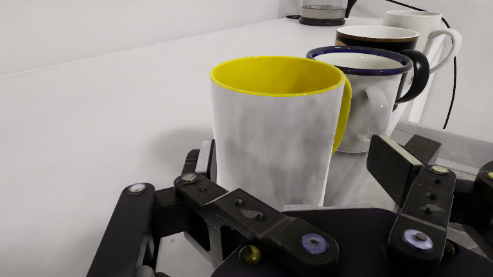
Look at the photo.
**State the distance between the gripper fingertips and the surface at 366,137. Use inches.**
3.7 in.

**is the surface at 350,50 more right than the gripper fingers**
Yes.

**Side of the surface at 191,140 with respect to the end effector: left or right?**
Left.

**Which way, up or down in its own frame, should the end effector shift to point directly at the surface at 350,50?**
Up.

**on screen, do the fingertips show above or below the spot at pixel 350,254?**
Above.

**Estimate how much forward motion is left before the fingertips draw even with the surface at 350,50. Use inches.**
6.1 in.

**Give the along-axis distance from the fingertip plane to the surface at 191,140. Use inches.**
4.6 in.

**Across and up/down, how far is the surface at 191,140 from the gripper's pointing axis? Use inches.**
3.0 in left, 1.9 in down.

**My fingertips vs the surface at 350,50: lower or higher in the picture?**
Lower.

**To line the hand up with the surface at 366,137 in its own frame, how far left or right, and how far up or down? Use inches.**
2.9 in right, 0.8 in down.

